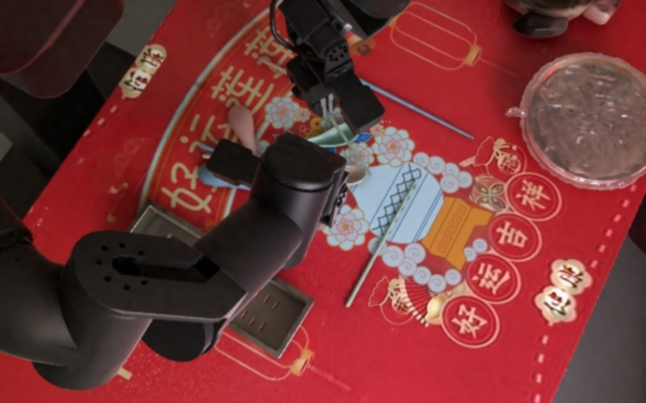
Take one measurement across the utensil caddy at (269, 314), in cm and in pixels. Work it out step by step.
True size ≈ 9.7 cm
Endpoints: (252, 342), (289, 284)
Size in pixels = sqrt((289 - 252)^2 + (342 - 284)^2) = 69 px
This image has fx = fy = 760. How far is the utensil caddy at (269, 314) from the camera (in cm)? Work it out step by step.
Distance from the camera = focal length * true size / size in pixels = 760 * 9.7 / 69 = 106.8 cm
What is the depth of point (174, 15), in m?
1.25
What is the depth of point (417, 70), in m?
1.23
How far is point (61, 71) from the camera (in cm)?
88.6
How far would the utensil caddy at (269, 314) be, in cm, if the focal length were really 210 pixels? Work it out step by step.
Distance from the camera = focal length * true size / size in pixels = 210 * 9.7 / 69 = 29.5 cm
